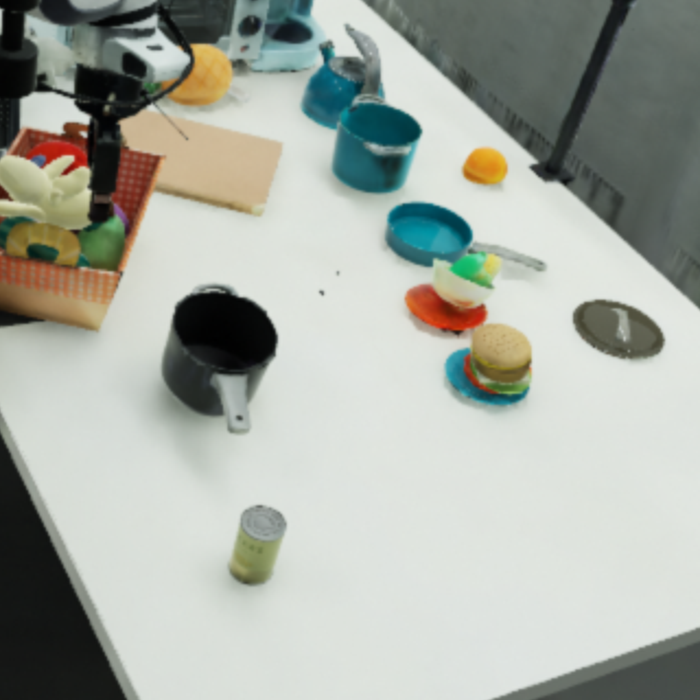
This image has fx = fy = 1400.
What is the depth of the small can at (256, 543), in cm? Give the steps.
Real size: about 7.4 cm
Opposite edges: (245, 583), (268, 507)
Size in the image = sqrt((268 - 245)^2 + (583 - 507)^2) = 79 px
Distance from the camera = focal length * real size / size in the image = 1400 * 7.4 / 79 = 131.1 cm
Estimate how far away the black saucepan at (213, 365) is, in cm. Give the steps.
Real size: about 13.7 cm
Opposite edges: (197, 413), (238, 293)
Size in the image = sqrt((238 - 197)^2 + (413 - 293)^2) = 127 px
Distance from the camera = focal length * real size / size in the image = 1400 * 13.7 / 127 = 151.0 cm
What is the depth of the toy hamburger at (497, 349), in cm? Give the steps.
Real size: about 7.8 cm
Opposite edges: (497, 323), (497, 393)
Size in the image = 393 - 323 = 70 px
Distance from the camera = focal length * real size / size in the image = 1400 * 7.8 / 70 = 156.0 cm
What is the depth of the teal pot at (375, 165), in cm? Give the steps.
Real size: about 10.8 cm
Opposite edges: (336, 133), (413, 158)
Size in the image = sqrt((413 - 336)^2 + (158 - 133)^2) = 81 px
Distance from the camera = focal length * real size / size in the image = 1400 * 10.8 / 81 = 186.7 cm
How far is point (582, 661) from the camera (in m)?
1.294
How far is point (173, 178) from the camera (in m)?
1.825
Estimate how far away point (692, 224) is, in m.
2.400
